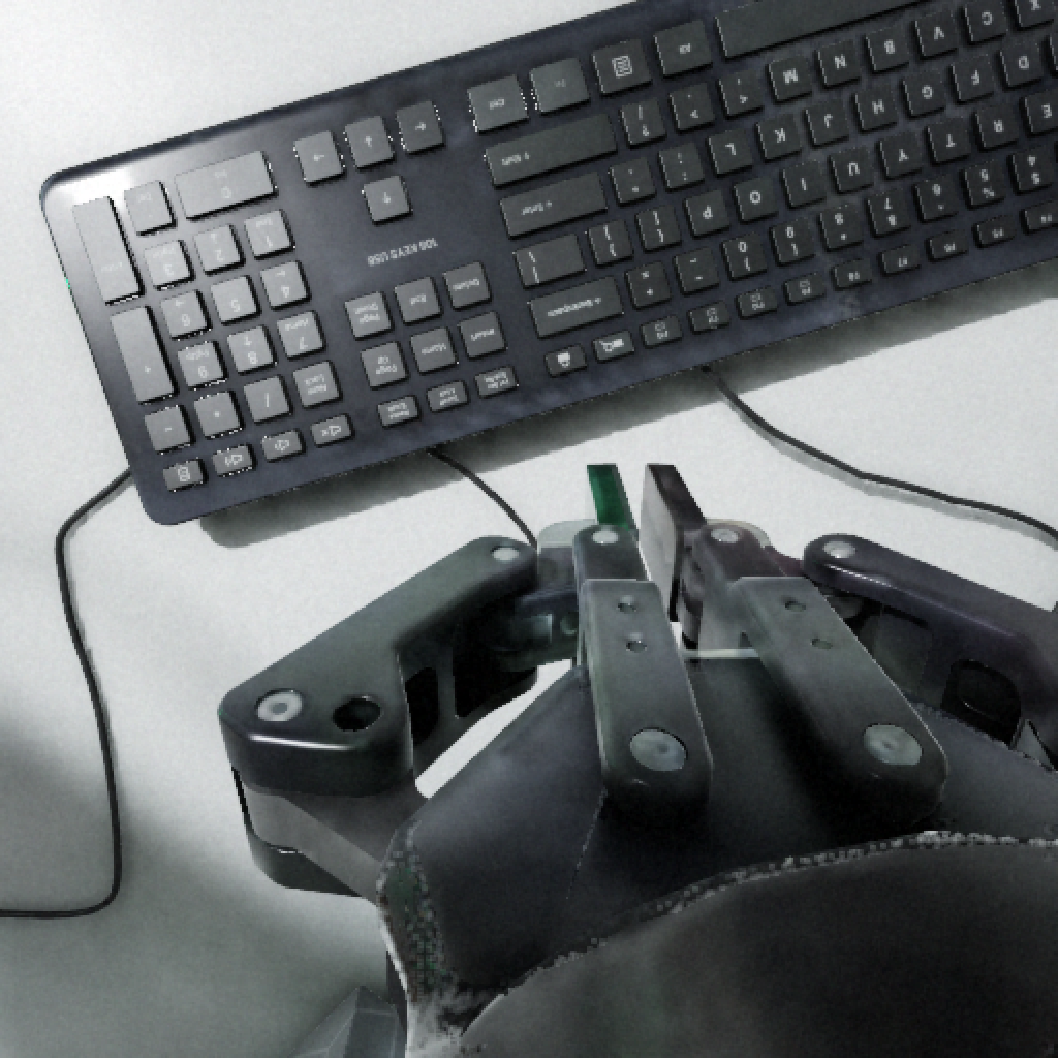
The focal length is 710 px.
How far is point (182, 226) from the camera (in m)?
0.264
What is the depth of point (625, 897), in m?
0.066
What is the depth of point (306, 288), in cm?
26.6
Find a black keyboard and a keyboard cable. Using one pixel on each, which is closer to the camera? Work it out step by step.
Black keyboard: pixel (643, 255), depth ≈ 27.0 cm
Keyboard cable: pixel (34, 916), depth ≈ 31.7 cm
Depths: 27.0 < 31.7
Closer: black keyboard
